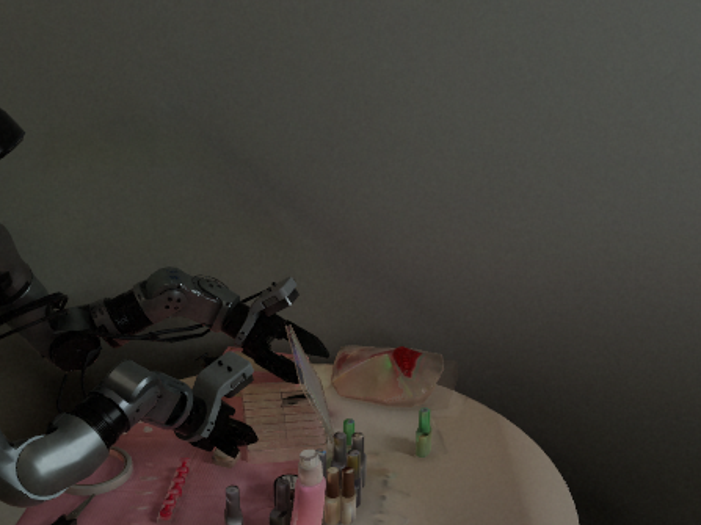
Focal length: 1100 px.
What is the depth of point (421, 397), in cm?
155.5
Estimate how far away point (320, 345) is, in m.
1.55
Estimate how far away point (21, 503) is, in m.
1.12
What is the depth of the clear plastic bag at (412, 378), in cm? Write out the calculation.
Physical size: about 18.5 cm
Edge pixels: (331, 376), (457, 380)
Apparent size = sqrt((457 - 331)^2 + (380 - 376)^2) = 126 px
Depth = focal length * physical size / apparent size = 1100 * 18.5 / 126 = 161.5 cm
